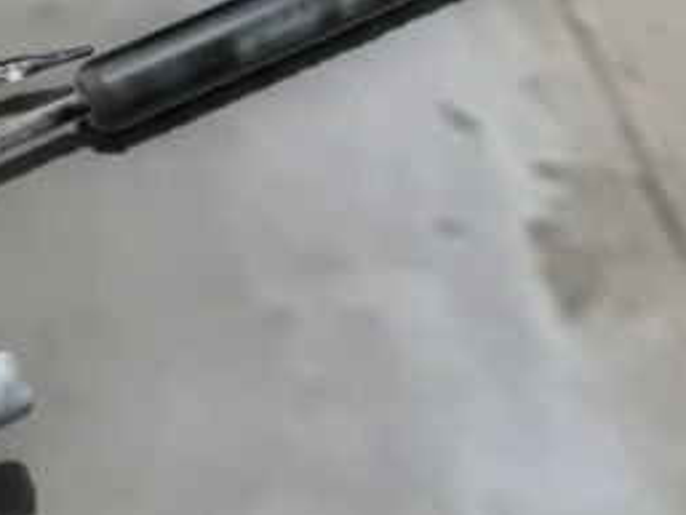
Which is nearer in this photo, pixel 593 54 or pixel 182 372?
pixel 182 372

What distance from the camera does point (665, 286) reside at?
0.230 meters

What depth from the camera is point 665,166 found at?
0.787 ft

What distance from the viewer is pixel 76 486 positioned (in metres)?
0.212

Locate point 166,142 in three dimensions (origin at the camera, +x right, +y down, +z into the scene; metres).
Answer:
(-0.022, -0.014, 0.239)

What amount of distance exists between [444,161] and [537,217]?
1.4cm

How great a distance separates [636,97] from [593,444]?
51 millimetres

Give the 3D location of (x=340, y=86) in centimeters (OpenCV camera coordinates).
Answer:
(0.0, -2.2, 24.6)

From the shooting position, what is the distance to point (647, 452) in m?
0.217

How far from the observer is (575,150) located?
0.241 meters

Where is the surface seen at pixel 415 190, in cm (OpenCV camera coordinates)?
(0.9, -0.8, 23.6)

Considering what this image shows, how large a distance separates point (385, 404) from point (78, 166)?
1.97 inches

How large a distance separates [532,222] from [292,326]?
0.033 m

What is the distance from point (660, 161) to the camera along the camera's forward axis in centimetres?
24.0

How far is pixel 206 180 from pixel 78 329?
2.6 centimetres

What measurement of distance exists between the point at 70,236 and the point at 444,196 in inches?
1.80

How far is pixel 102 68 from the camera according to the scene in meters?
0.234

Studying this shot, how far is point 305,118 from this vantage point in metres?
0.242

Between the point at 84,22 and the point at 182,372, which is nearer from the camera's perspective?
the point at 182,372

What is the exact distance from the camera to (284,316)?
0.225 metres
